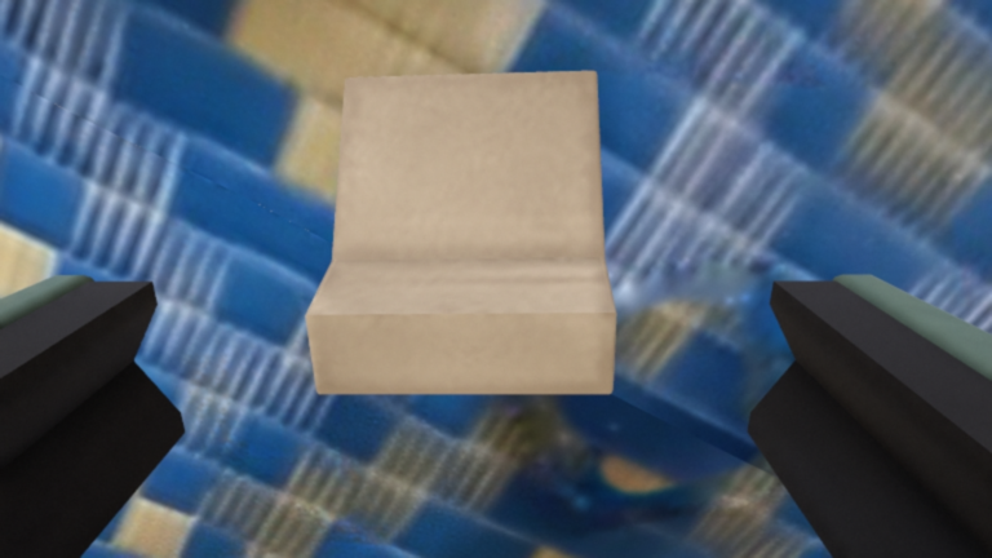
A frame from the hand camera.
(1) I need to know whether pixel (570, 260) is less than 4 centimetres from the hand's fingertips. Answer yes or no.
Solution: Yes.
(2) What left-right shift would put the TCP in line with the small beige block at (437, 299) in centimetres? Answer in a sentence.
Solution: It comes to 0.5 centimetres left.
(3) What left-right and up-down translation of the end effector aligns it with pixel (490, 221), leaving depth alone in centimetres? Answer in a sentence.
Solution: The offset is 0.3 centimetres right and 0.9 centimetres up.
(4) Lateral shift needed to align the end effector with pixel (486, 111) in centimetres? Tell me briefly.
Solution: Should be 0.2 centimetres right.
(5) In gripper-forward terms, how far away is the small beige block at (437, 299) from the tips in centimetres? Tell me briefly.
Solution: 0.7 centimetres forward.
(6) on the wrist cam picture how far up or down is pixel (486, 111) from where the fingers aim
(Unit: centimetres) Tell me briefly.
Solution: Just 2.7 centimetres up.
